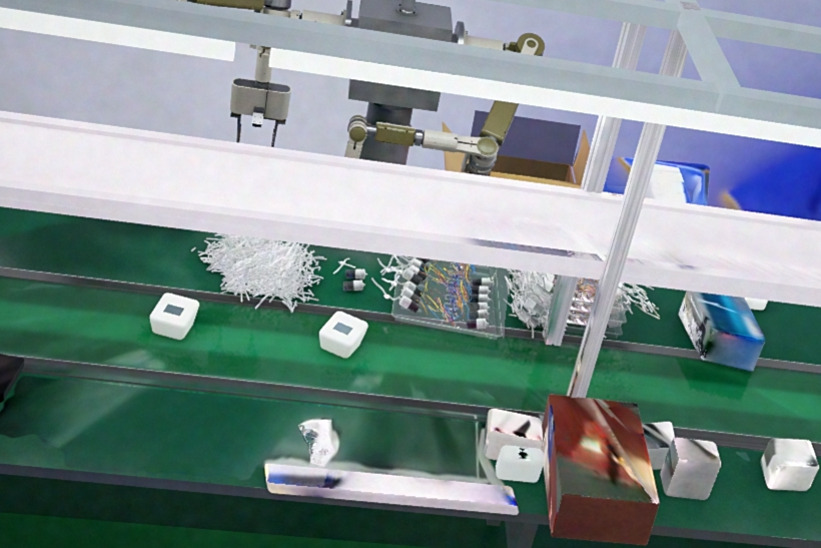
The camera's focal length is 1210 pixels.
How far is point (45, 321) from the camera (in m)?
2.995
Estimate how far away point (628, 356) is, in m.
3.350
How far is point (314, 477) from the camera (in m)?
2.693
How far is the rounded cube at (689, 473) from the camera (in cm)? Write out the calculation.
Physical size ≈ 14.1 cm
Opposite edges: (687, 497), (693, 439)
Size in the image = √((693 - 687)² + (497 - 439)²) = 58 px
Depth = focal length · physical size / size in the image = 1210 · 14.1 / 58 = 294.2 cm
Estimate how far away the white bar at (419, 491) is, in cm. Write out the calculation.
Physical size ≈ 56.2 cm
Opposite edges: (266, 477), (516, 500)
Size in the image = √((516 - 266)² + (500 - 477)²) = 251 px
Depth = focal length · physical size / size in the image = 1210 · 56.2 / 251 = 270.9 cm
